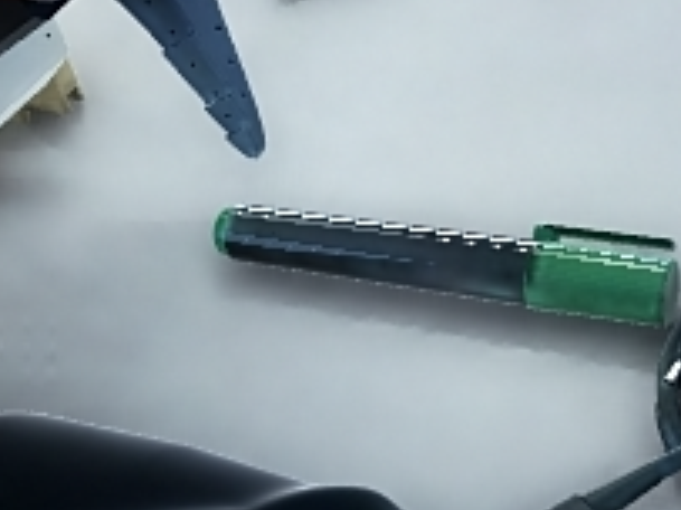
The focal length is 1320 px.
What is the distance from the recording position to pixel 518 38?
0.42m

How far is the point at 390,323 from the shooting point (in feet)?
1.12

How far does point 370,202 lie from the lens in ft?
1.25

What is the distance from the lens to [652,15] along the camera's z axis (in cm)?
41.5

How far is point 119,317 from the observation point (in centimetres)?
37.0

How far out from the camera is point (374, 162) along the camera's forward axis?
1.293 feet

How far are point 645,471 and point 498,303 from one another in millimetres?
76

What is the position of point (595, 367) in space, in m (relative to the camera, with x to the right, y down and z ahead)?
(0.061, 0.027, 0.314)

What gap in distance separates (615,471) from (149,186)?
186 millimetres

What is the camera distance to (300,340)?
345 millimetres

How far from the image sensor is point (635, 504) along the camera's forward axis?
0.926 ft

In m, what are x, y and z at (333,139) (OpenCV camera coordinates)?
(-0.002, -0.035, 0.408)

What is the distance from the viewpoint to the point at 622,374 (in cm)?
31.0

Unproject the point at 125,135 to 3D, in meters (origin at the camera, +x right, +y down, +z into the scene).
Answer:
(-0.071, -0.039, 0.438)
